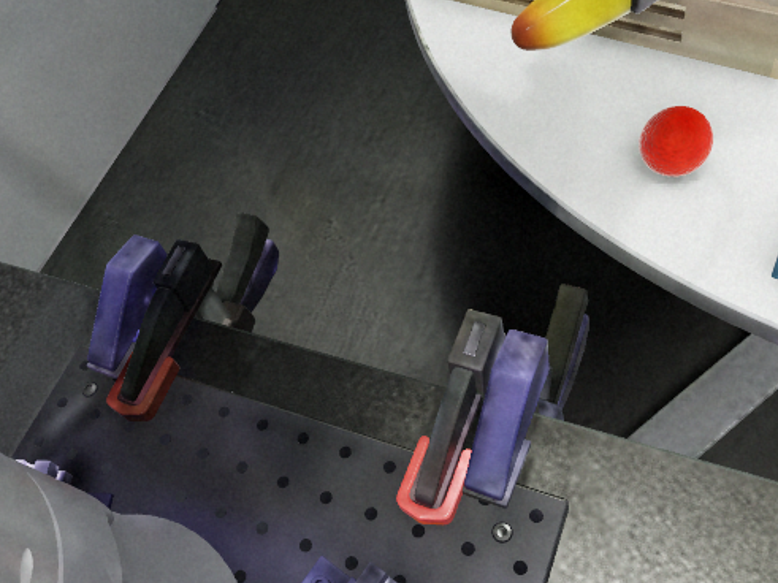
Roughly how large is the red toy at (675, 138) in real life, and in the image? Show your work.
Physical size ~ 4.2 cm
Edges: (675, 106), (675, 175)
Apparent size = 175 - 106 = 69 px
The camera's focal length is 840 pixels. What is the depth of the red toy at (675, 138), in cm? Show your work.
Distance = focal length * physical size / apparent size = 840 * 4.2 / 69 = 51.1 cm
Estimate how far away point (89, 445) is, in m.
0.476
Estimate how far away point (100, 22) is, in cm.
162.3
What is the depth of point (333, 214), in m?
1.536
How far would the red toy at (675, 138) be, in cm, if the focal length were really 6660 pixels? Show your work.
Distance = focal length * physical size / apparent size = 6660 * 4.2 / 69 = 405.4 cm
